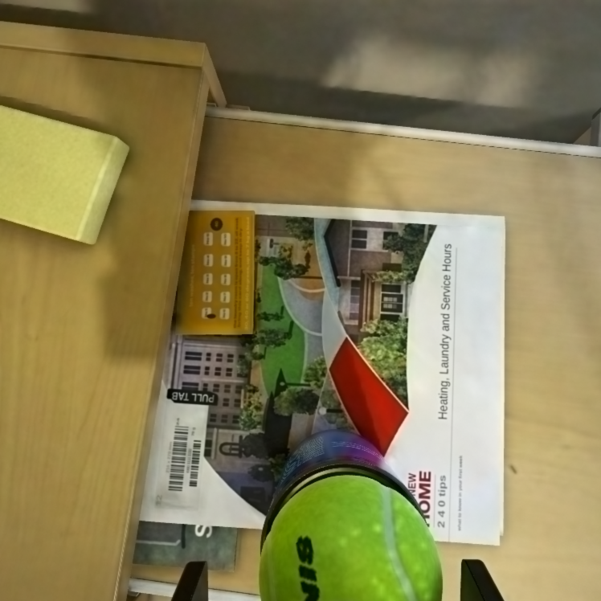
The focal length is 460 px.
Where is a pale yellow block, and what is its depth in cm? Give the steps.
Position in the image: (32, 160)
Opposite edges: (4, 219), (35, 115)
Apparent size = √((35 − 4)² + (219 − 115)²) = 109 px
True size ≈ 6.9 cm
Distance = focal length × true size / apparent size = 460 × 6.9 / 109 = 29.1 cm
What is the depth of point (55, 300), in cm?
29.7
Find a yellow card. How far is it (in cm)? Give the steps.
Position in the image: (213, 239)
Opposite edges: (214, 334), (215, 210)
Apparent size = √((215 − 214)² + (334 − 210)²) = 124 px
True size ≈ 8.8 cm
Distance = focal length × true size / apparent size = 460 × 8.8 / 124 = 32.6 cm
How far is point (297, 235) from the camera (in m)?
0.334
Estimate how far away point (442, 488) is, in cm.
31.0
